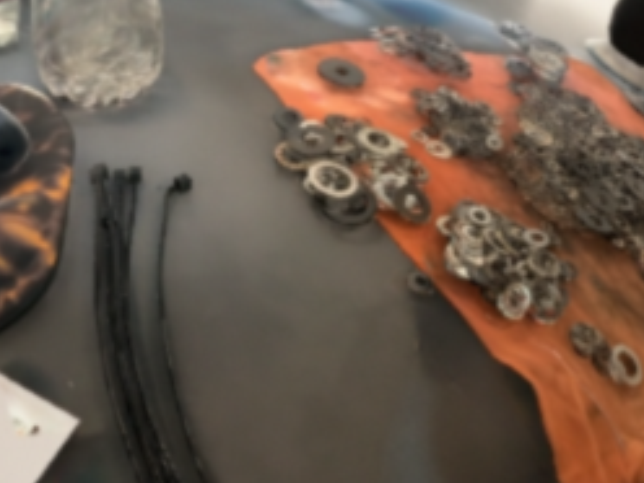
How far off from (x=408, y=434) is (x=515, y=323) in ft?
0.30

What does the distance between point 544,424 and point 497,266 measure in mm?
83

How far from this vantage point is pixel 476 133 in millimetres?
354

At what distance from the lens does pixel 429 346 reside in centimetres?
24.2

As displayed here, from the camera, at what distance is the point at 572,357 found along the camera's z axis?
259 mm

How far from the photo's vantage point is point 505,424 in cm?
22.5

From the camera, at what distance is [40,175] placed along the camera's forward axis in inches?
9.77

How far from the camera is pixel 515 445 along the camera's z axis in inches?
8.63

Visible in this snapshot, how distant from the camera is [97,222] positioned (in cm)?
23.6

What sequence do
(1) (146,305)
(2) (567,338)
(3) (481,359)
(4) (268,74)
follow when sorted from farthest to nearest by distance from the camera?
1. (4) (268,74)
2. (2) (567,338)
3. (3) (481,359)
4. (1) (146,305)

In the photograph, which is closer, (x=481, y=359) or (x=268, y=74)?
(x=481, y=359)

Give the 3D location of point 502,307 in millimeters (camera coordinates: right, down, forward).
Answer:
(91, 30, 255)

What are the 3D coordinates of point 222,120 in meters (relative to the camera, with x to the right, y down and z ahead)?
(-0.059, -0.075, 0.318)

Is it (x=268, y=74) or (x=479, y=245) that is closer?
(x=479, y=245)

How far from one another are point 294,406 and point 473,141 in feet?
0.73

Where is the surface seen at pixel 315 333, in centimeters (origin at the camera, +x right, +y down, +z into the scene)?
(-0.3, 4.0, 23.2)

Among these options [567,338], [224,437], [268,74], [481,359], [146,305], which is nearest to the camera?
[224,437]

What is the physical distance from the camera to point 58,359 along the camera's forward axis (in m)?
0.19

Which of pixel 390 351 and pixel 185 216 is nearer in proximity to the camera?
pixel 390 351

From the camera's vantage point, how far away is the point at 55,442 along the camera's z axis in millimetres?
169

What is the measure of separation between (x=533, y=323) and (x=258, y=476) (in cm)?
16.6

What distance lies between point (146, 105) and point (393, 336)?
206 millimetres

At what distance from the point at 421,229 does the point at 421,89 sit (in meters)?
0.15
